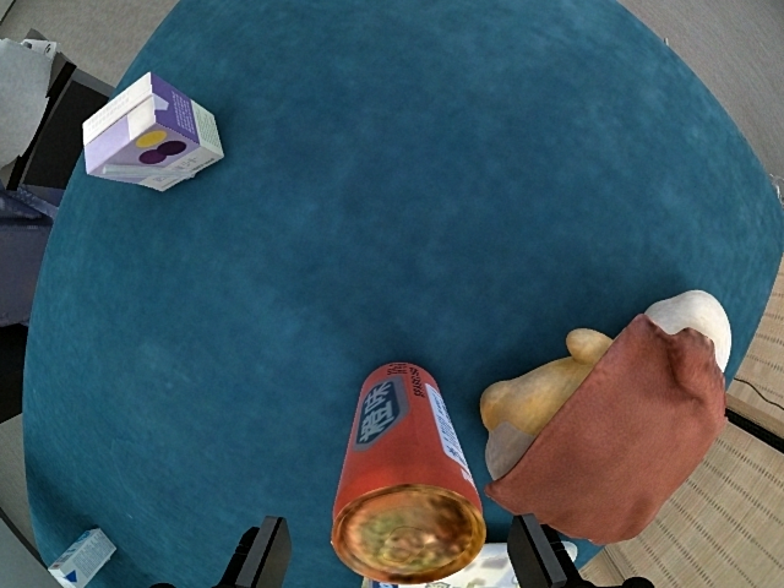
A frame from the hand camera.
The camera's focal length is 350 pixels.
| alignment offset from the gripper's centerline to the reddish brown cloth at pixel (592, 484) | right by 111 millimeters and down by 22 millimeters |
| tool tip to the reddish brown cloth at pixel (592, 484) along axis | 38 millimeters |
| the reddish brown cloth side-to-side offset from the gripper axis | right by 111 millimeters |
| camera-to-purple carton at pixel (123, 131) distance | 143 millimeters |
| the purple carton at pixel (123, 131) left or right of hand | left |
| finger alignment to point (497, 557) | right by 87 millimeters and down by 147 millimeters |
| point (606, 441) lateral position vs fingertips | right by 115 millimeters |
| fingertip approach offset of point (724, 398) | 45 millimeters |
